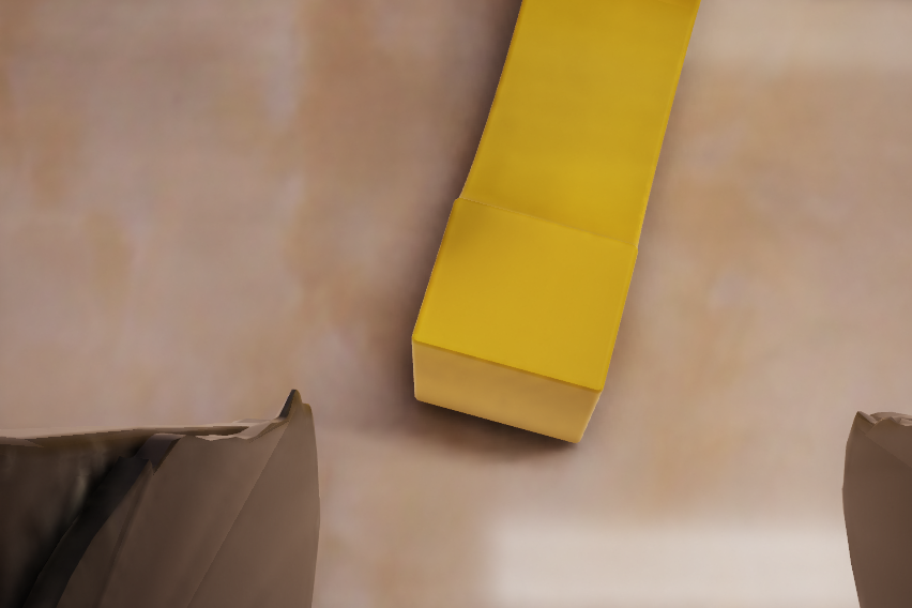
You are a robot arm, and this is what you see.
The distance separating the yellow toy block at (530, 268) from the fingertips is 42 mm.
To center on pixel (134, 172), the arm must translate left.
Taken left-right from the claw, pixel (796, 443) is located 31 mm to the right.
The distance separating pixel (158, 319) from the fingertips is 84 mm.
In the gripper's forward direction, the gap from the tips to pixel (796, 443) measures 42 mm.
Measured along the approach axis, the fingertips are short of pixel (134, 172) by 70 mm.
